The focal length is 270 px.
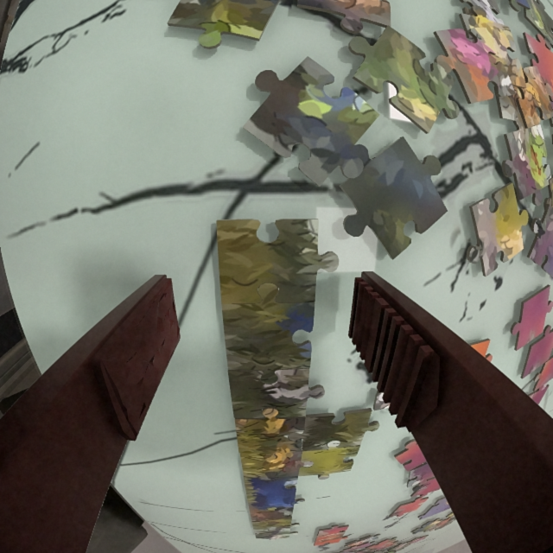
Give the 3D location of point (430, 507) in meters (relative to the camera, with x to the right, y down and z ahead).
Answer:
(0.163, 0.245, 0.181)

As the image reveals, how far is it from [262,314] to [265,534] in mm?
228

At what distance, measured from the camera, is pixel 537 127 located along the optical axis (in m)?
0.070

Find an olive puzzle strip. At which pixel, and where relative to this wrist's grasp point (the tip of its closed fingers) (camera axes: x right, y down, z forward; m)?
[281, 278], offset (0.005, -0.009, 0.006)

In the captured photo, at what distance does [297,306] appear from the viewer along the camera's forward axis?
0.091 metres

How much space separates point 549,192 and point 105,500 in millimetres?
780

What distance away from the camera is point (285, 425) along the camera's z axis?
110mm

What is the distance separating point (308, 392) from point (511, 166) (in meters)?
0.129

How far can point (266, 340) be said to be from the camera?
0.310 ft

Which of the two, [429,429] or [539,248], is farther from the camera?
[539,248]

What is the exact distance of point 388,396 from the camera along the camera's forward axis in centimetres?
5.4

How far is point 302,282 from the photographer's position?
88mm

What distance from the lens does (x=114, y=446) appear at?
0.124 ft

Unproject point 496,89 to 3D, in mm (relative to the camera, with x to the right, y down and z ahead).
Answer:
(87, -74, 64)

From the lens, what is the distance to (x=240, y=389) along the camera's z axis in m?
0.102

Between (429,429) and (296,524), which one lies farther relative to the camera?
(296,524)

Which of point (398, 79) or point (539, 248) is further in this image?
point (539, 248)

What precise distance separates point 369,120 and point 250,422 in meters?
0.126
